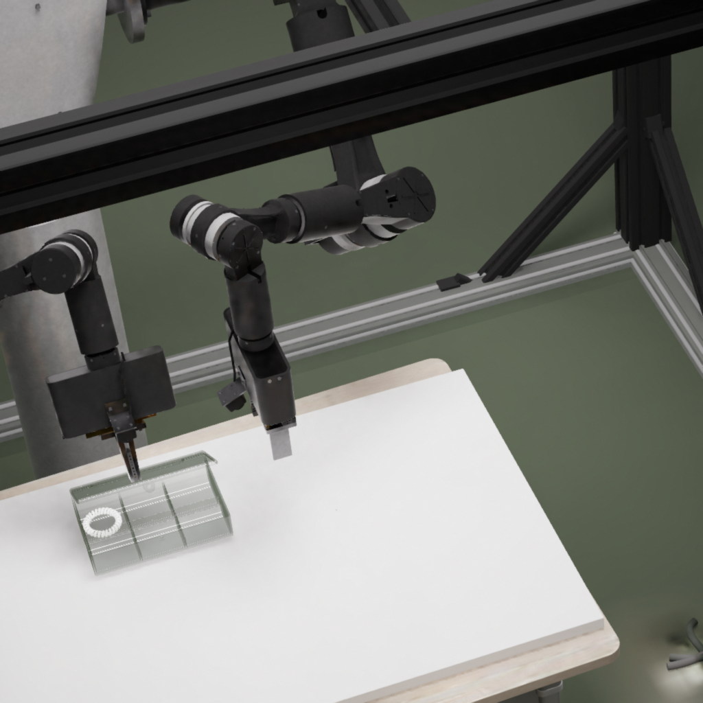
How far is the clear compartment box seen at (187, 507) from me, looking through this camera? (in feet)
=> About 9.5 ft
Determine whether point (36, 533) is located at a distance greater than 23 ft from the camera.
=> No
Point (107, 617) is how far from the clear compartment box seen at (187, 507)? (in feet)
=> About 0.6 ft
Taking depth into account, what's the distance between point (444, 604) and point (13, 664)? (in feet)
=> About 1.7 ft
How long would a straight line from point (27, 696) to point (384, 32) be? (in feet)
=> About 5.4 ft
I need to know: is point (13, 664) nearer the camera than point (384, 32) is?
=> No
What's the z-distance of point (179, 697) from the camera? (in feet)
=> About 8.8 ft
